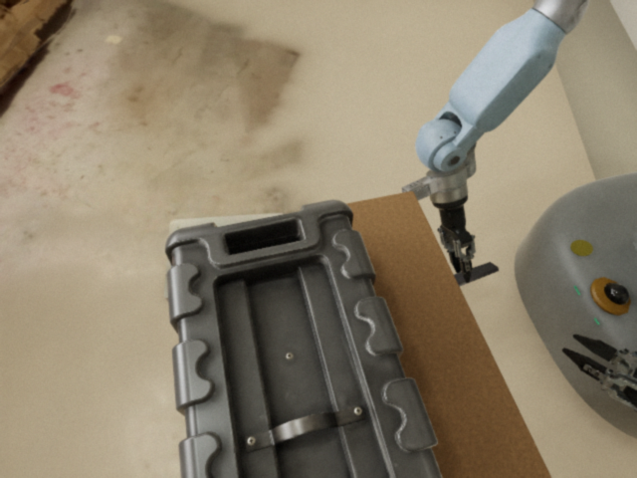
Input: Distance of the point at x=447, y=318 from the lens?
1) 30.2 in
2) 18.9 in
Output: 2
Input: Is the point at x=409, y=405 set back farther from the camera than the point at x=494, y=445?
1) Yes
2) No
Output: 2
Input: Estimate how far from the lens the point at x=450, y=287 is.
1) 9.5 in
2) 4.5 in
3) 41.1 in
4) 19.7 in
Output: 4
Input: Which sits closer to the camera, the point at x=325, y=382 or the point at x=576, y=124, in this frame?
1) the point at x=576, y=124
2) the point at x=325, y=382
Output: 2
